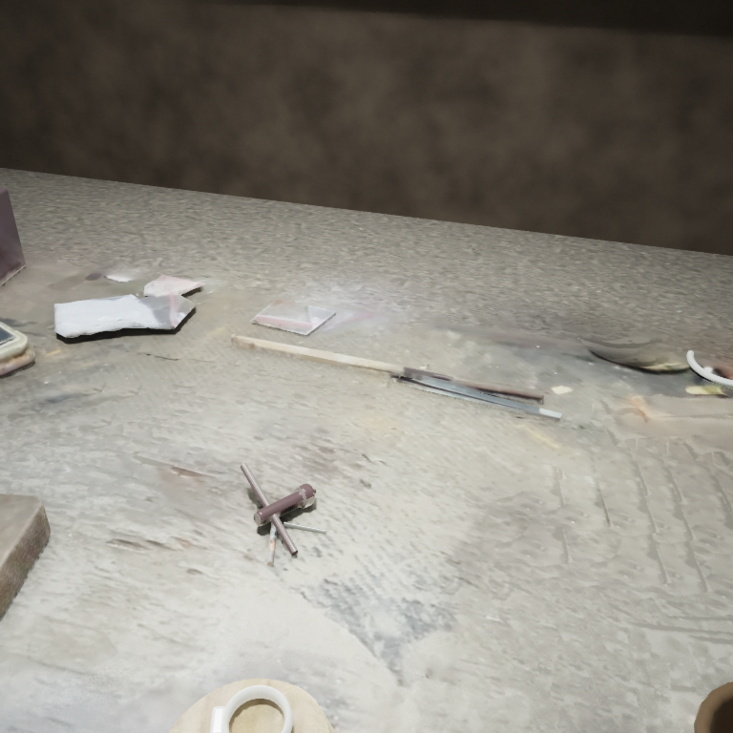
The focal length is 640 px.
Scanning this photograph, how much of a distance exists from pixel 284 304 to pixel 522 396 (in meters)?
0.201

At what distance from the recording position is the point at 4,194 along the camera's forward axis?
1.646 feet

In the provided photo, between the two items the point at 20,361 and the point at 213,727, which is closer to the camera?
the point at 213,727

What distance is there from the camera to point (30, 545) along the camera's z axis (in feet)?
0.926

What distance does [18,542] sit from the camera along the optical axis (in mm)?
273

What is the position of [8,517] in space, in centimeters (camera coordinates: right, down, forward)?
(-15.9, 6.7, 28.3)

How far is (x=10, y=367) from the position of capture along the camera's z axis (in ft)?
1.334

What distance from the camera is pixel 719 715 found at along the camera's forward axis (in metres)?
0.216

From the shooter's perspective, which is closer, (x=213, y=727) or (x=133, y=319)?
(x=213, y=727)

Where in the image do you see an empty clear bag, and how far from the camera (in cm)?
[308, 320], 48.4 cm

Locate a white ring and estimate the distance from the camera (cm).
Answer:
(218, 721), 19.0 cm

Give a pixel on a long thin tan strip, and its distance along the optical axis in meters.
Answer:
(342, 360), 0.436 meters

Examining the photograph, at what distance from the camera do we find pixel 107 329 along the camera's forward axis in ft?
1.460

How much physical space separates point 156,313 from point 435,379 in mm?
207

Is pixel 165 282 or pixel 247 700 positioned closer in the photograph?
pixel 247 700

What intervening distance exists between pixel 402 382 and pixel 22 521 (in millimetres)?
232

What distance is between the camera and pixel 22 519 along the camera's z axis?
0.926 ft

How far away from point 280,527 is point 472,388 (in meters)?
0.171

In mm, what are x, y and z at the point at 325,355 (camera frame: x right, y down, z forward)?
(-28, -8, 440)

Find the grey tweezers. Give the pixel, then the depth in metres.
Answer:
(442, 387), 0.416 metres

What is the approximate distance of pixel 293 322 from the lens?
48.2cm
